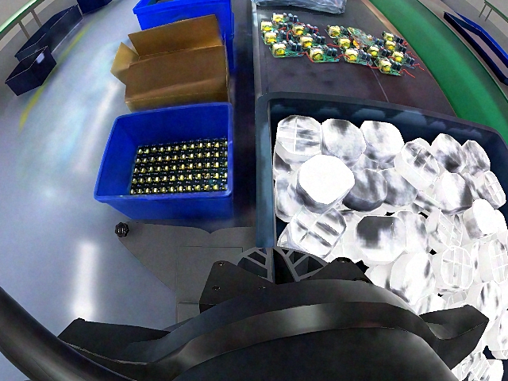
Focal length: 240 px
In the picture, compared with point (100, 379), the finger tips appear higher.
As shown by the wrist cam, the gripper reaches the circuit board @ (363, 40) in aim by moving up.
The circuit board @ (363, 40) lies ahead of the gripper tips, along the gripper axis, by 9.0 inches.
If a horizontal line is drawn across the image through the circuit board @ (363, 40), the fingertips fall below it.
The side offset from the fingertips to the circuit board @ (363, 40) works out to 7.6 inches to the right.
